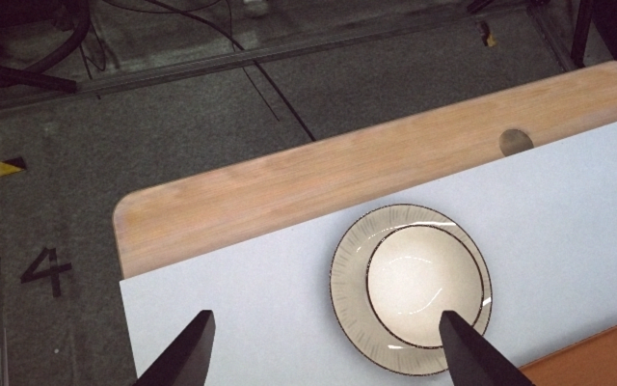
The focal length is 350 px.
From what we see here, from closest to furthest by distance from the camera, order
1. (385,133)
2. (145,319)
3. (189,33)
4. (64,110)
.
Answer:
(145,319)
(385,133)
(64,110)
(189,33)

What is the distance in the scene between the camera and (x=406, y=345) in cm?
37.3

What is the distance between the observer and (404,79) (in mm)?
1262

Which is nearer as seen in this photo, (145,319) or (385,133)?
(145,319)

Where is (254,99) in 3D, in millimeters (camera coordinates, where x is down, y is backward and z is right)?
(-318, -1183, -186)

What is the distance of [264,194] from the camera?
0.445 meters

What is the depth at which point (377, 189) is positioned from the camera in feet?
1.507

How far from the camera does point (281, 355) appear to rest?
372mm

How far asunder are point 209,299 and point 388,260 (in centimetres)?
20.4

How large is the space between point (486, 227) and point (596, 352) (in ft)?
0.587

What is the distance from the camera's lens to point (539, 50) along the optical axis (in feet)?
4.452

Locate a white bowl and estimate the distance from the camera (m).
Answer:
(428,284), 0.388 m

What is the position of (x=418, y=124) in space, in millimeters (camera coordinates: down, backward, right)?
(-97, -493, 157)

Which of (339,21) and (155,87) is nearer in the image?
(155,87)

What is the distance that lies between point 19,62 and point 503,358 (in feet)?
5.040

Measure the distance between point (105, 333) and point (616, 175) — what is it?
1.145 metres

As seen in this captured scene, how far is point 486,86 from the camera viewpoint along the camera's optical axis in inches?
50.57

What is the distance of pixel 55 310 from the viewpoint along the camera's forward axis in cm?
94.1
